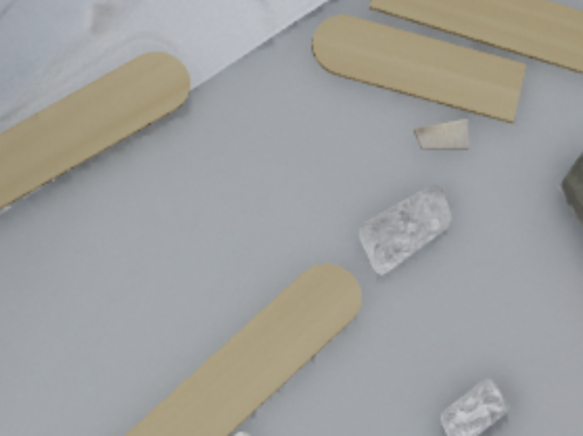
the grey marbled scrap at pixel column 379, row 238 distance from viewpoint: 867 mm
distance from camera to the spot at column 285, row 355: 851 mm
estimated depth of the spot at column 49, row 109: 865 mm
